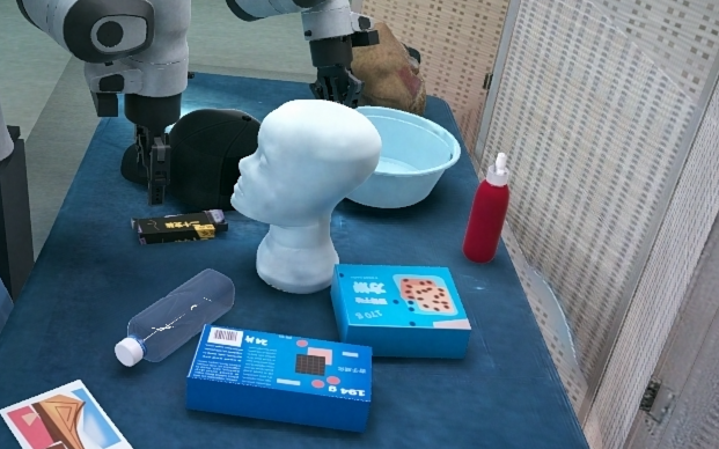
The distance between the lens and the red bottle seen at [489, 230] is 1.30m.
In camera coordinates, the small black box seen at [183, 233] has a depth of 1.27m.
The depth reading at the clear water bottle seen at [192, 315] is 1.06m.
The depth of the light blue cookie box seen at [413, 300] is 1.14m.
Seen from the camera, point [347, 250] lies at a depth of 1.32m.
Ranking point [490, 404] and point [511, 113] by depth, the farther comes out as point [511, 113].
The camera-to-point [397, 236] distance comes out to 1.37m.
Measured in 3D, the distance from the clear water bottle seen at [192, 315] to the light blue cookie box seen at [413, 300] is 0.29m.
